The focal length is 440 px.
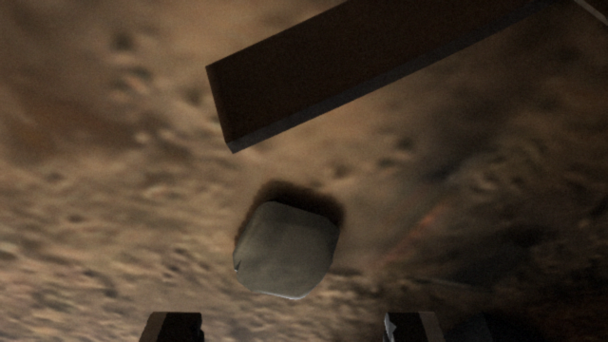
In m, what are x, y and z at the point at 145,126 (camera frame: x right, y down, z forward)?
(-0.049, -0.014, 0.137)

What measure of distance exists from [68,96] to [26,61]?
0.014 m

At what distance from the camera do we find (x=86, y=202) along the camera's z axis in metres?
0.157

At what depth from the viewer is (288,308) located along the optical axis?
0.204m

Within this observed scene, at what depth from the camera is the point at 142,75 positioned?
0.411ft

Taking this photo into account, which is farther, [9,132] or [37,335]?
[37,335]

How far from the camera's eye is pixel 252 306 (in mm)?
202

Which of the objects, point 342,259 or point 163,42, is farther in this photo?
point 342,259

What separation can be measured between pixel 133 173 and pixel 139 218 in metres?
0.022

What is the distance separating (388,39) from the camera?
6.9cm

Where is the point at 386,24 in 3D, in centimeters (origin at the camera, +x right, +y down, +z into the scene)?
(1.3, -2.4, 7.2)

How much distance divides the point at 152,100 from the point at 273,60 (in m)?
0.067

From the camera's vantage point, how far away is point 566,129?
0.462 feet

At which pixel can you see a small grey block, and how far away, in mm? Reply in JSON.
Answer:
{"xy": [285, 236], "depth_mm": 163}

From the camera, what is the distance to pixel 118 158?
5.69 inches

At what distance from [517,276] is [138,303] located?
168mm

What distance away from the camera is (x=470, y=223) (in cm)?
16.9

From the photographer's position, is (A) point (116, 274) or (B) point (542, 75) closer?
(B) point (542, 75)
